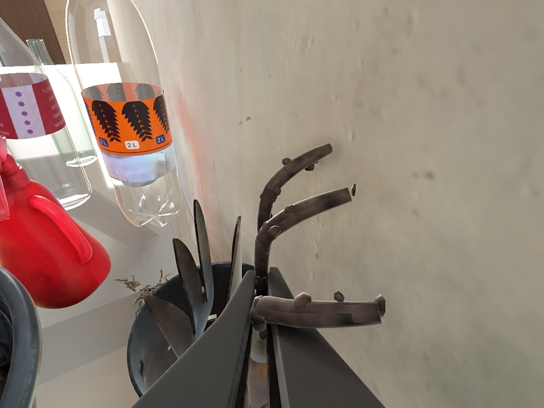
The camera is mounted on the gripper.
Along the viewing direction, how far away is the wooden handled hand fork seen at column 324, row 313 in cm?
5.9

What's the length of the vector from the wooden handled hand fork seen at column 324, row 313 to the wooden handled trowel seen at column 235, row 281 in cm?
7.4

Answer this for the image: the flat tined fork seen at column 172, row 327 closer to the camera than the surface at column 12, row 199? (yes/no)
Yes

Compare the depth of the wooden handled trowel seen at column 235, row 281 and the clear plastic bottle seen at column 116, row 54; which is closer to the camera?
wooden handled trowel

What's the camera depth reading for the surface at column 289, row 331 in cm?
6.8

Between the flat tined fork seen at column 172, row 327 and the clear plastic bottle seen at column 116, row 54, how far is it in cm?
32.6

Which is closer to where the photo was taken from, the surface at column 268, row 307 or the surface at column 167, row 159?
surface at column 268, row 307

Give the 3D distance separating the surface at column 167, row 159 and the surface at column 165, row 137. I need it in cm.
3.4

